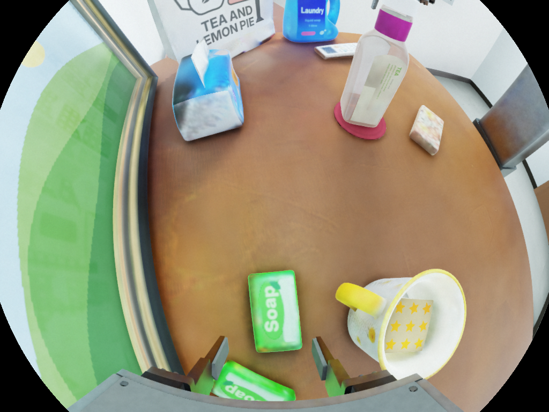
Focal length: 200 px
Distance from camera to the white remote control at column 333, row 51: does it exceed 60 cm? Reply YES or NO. NO.
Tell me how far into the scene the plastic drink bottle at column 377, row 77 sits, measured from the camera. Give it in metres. 0.181 m.
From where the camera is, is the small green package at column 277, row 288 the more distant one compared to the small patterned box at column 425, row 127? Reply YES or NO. NO.
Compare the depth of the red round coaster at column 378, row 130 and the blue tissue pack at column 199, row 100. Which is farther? The red round coaster.
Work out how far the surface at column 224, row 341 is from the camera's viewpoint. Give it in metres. 0.130 m.
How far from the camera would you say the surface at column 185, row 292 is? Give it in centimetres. 19.8 cm.
